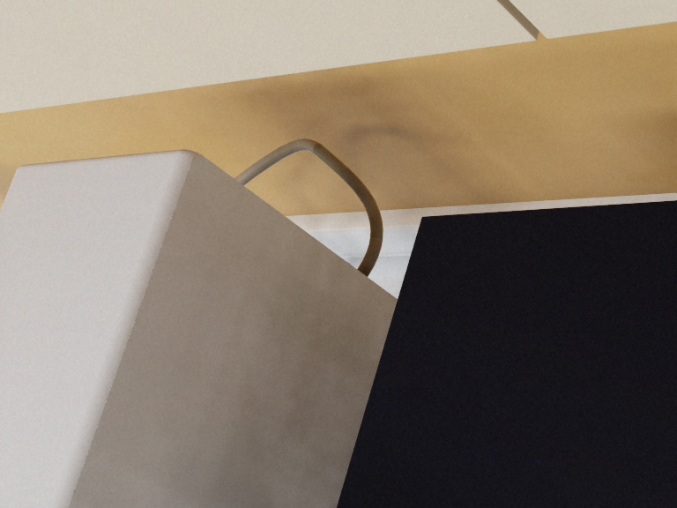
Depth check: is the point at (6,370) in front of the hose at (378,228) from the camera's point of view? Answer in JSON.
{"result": true}
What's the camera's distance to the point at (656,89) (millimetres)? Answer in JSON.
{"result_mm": 1079}
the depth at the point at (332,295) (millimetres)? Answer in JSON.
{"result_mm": 1100}
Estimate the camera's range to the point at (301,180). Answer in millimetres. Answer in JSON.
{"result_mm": 1382}
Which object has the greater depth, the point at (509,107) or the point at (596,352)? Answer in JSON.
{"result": "point at (509,107)"}
